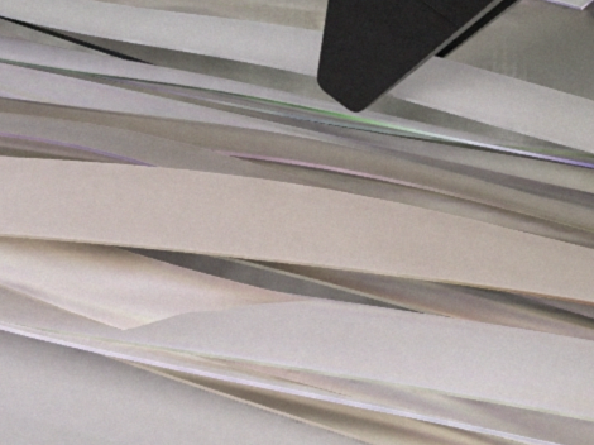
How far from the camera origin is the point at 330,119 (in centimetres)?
31.7

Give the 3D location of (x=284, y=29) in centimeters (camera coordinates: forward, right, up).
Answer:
(32.7, -0.3, 4.1)

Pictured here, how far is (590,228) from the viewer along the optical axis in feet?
0.827

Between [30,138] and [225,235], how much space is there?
0.163ft

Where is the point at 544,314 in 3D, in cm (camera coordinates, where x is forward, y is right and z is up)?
(23.7, 3.8, -1.4)

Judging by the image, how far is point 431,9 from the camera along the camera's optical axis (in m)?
0.276

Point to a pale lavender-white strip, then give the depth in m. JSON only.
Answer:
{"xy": [182, 79], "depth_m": 0.325}

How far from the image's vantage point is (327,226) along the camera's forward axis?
0.237 meters

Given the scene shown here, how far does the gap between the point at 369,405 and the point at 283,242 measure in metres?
0.033

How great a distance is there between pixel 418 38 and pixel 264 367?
0.269 ft

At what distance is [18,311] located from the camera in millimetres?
236

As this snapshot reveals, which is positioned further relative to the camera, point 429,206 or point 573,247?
point 429,206

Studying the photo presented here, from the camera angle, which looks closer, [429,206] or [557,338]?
[557,338]

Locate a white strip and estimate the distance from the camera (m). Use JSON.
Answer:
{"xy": [273, 51], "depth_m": 0.318}

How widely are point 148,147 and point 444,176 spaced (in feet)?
0.170

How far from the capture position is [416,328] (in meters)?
0.229

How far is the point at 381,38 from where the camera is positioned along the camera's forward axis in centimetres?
28.7

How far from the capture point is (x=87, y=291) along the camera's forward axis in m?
0.238

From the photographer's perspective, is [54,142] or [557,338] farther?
[54,142]
